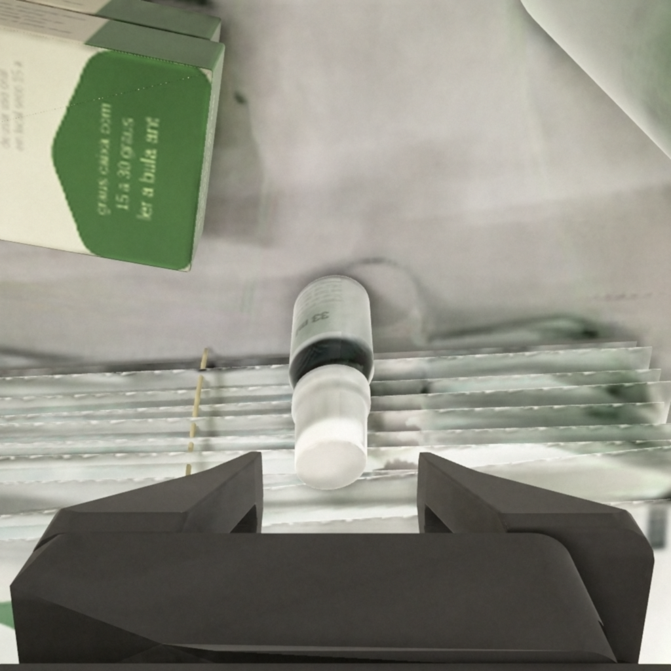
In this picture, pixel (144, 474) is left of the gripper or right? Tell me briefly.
Left for pixel (144, 474).
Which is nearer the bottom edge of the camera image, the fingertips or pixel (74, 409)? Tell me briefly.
The fingertips are closer to the bottom edge than pixel (74, 409).
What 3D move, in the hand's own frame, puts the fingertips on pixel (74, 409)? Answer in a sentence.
It's 8.7 cm left, 1.6 cm down and 7.2 cm forward in the gripper's frame.
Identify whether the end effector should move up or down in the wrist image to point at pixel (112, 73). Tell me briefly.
Move the hand up.
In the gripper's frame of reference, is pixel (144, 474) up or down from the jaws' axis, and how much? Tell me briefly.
Move 2.1 cm down.
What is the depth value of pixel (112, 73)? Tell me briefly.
Depth: 17.1 cm.
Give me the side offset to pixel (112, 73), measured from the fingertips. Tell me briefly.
5.0 cm left to line up with pixel (112, 73).
